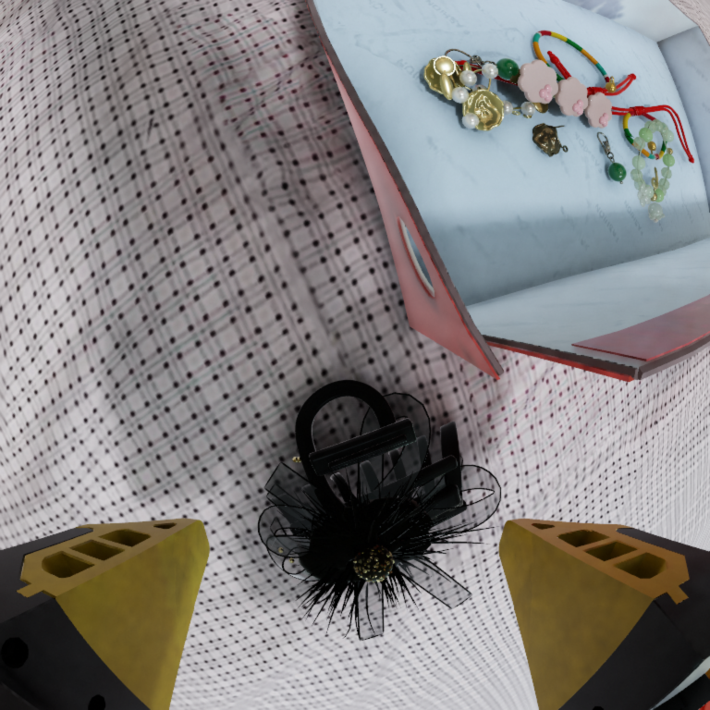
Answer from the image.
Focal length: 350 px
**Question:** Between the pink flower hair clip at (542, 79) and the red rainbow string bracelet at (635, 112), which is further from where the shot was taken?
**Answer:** the red rainbow string bracelet

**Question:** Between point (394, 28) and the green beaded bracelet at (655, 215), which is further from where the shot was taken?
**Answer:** the green beaded bracelet at (655, 215)

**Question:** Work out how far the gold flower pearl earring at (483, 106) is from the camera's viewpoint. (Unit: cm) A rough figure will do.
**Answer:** 10 cm

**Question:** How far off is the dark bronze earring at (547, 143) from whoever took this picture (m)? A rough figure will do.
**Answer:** 0.11 m

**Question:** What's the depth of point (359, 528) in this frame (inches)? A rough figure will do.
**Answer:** 4 in

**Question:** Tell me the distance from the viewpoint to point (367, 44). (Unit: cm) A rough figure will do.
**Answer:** 9 cm

